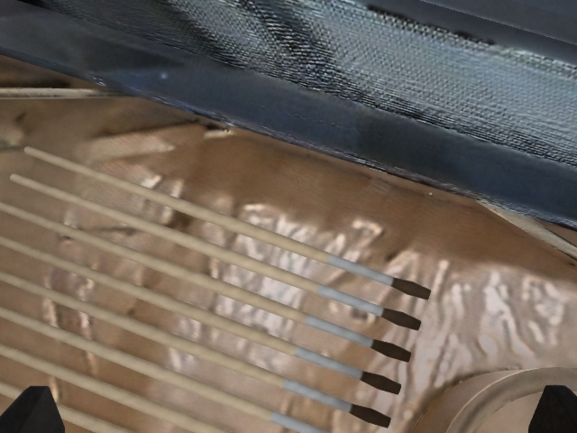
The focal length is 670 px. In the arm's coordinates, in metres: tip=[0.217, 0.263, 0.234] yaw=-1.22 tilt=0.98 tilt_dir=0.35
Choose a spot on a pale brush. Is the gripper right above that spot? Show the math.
Pale brush: pixel (207, 392)
Spot straight below the gripper: (288, 404)
Error right in the image ~ -0.031 m
Error up in the image ~ 0.004 m
Image right, in the arm's axes = (cos(yaw), sin(yaw)) = (cos(-1.22), sin(-1.22)) = (0.344, -0.939)
Image up, in the arm's axes = (-sin(yaw), cos(yaw)) = (0.939, 0.344)
Move = error right * image right + error up * image up = -0.031 * (0.344, -0.939) + 0.004 * (0.939, 0.344) = (-0.007, 0.030) m
Target = tip + move = (0.217, 0.263) + (-0.007, 0.030) = (0.210, 0.293) m
Length of the move = sqrt((-0.007)**2 + 0.030**2) = 0.031 m
Lined up (within 0.02 m)? 0.031 >= 0.02, so no
